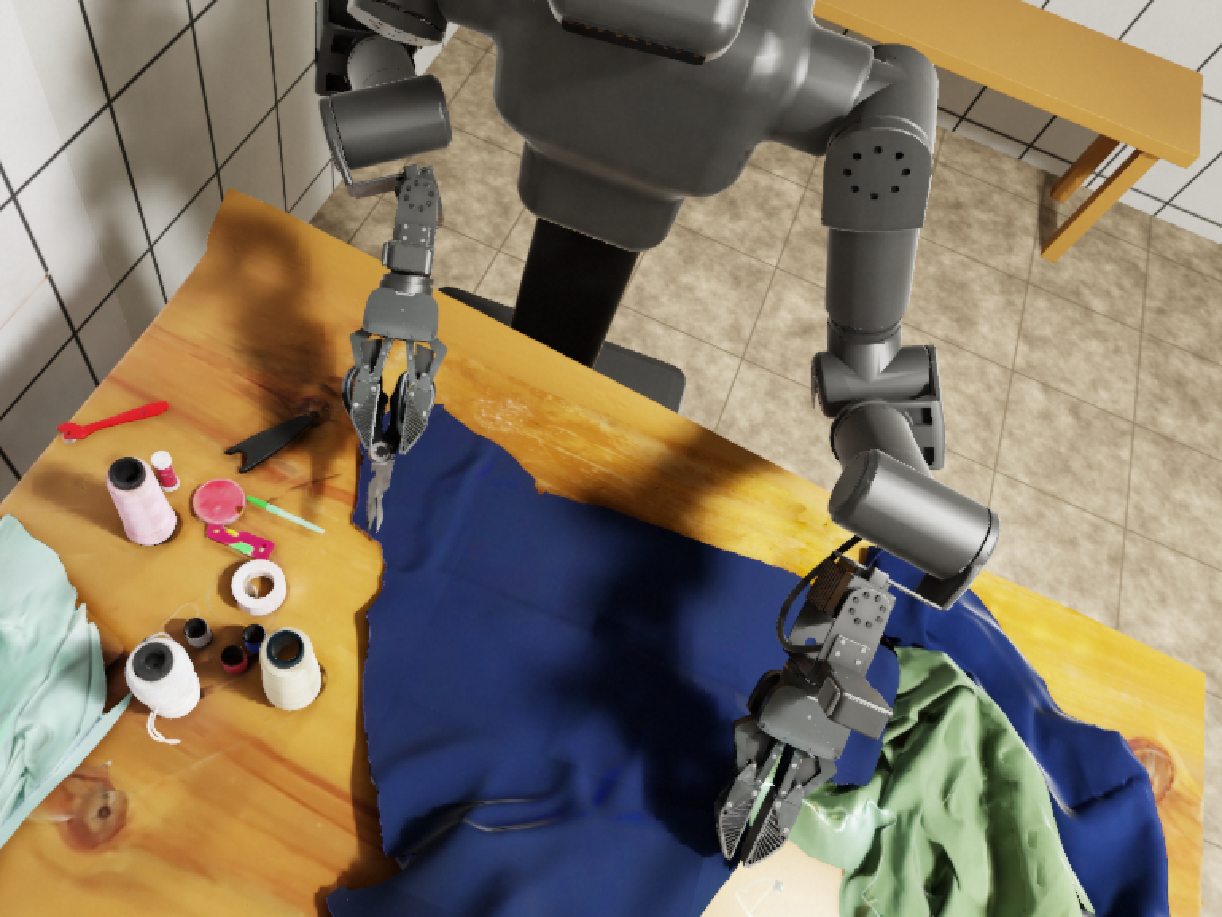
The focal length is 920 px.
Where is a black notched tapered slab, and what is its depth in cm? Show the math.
Pixel: (269, 441)
Endpoints: (245, 456), (310, 417)
Size in the image = sqrt((310 - 245)**2 + (456 - 417)**2) = 76 px
True size ~ 8.7 cm
Depth = focal length * true size / size in the image = 920 * 8.7 / 76 = 105.3 cm
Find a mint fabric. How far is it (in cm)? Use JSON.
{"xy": [24, 721], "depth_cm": 85.9}
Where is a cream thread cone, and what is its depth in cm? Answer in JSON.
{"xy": [285, 688], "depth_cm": 85.5}
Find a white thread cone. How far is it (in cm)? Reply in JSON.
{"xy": [153, 659], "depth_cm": 82.0}
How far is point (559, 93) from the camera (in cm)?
83.6
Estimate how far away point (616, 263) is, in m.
1.265
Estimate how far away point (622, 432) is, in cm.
114.3
